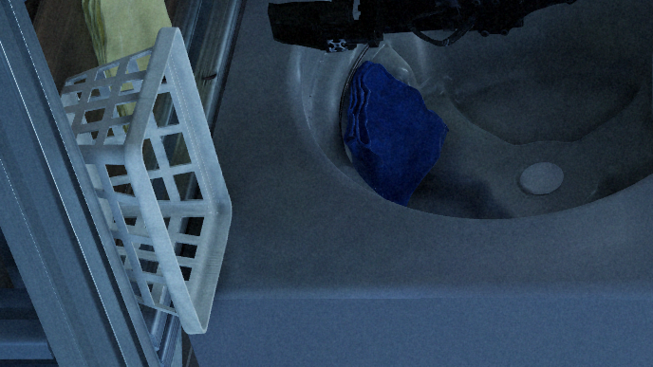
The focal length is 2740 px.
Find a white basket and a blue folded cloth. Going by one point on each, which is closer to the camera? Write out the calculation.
White basket: at (160, 64), depth: about 146.5 cm
Blue folded cloth: at (405, 141), depth: about 170.4 cm
Depths: 146.5 < 170.4
Closer: white basket
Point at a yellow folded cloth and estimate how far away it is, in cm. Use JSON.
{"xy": [111, 2], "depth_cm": 154.8}
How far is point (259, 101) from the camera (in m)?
1.645
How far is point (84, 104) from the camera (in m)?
1.473
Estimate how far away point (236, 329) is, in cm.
156.3
